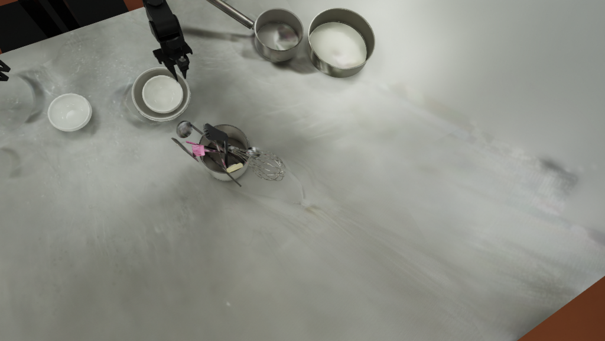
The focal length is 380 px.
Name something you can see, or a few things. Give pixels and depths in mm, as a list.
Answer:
- white bowl (160, 99): 1254 mm
- black slotted spatula (212, 136): 1120 mm
- steel pot (350, 42): 1441 mm
- steel saucepan (282, 42): 1398 mm
- steel whisk (233, 150): 1168 mm
- steel ladle (186, 126): 1104 mm

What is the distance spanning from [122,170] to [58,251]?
0.289 metres

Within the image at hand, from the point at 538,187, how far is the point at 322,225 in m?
0.827

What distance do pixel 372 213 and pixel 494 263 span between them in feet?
1.496

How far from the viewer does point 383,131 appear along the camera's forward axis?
53.93 inches

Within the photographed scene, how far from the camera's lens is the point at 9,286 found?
3.523ft

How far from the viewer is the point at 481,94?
1.473 metres

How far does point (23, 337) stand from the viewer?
104.8 cm

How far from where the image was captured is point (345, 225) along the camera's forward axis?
126.1cm

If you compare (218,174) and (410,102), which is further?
(410,102)

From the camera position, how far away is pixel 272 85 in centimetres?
135.2

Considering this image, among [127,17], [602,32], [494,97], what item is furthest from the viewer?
[602,32]

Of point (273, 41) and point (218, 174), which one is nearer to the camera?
point (218, 174)

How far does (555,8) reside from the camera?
5.384 ft

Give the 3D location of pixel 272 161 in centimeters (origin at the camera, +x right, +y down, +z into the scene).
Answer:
(-10.2, -3.1, 128.1)

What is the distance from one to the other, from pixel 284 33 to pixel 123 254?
36.55 inches

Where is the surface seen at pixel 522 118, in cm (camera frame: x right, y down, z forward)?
(84.9, -19.9, 147.2)

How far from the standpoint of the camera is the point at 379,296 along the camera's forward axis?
1219 mm
